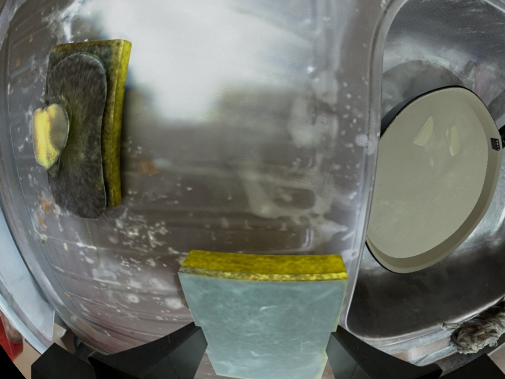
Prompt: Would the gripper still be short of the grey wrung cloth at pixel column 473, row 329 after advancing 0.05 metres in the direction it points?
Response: Nope.

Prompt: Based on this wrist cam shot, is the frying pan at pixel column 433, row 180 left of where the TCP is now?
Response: Nope.

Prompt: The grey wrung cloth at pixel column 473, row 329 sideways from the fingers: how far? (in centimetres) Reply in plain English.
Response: The lateral move that lines the hand up with the grey wrung cloth at pixel column 473, row 329 is 25.9 centimetres to the right.

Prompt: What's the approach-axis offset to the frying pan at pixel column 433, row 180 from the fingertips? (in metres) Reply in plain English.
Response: Counting only the direction the gripper points, the frying pan at pixel column 433, row 180 is ahead of the jaw tips by 0.114 metres.

